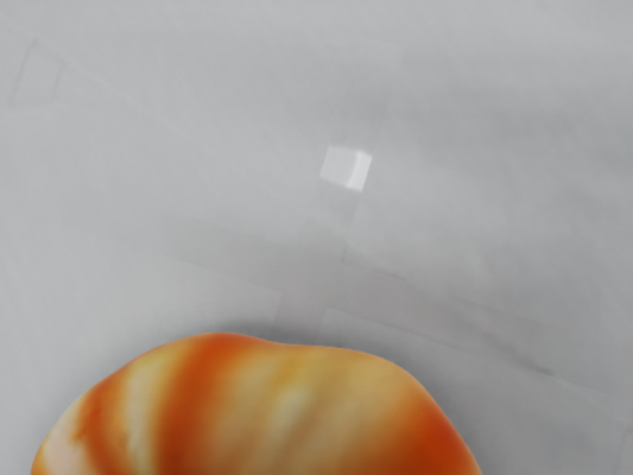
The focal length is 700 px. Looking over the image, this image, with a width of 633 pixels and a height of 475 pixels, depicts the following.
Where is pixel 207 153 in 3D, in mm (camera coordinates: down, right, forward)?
(-23, -30, 194)

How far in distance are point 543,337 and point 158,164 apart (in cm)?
11.2

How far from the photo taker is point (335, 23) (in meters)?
0.20

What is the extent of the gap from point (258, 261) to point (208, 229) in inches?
0.65

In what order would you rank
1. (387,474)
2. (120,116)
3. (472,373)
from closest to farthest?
(387,474), (472,373), (120,116)

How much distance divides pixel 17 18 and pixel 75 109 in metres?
0.04

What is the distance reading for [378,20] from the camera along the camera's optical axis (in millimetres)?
194

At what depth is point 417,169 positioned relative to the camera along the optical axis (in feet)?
0.61

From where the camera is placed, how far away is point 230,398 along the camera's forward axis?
5.69 inches

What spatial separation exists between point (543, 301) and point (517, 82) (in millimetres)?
58

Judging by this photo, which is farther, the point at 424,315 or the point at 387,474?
the point at 424,315

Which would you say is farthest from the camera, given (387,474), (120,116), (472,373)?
(120,116)

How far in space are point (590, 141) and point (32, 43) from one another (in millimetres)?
159

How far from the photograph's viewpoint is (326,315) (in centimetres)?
18.3

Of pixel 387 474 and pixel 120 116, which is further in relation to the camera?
pixel 120 116

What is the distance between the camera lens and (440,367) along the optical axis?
6.98 inches

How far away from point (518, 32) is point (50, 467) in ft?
0.52

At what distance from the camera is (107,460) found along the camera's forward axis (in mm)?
148

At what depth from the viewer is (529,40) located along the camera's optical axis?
0.19m

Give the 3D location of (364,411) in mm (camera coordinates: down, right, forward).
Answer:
(34, 9, 139)

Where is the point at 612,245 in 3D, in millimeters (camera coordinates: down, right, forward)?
(2, 74, 177)

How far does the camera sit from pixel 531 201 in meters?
0.18

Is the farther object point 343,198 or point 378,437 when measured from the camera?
point 343,198
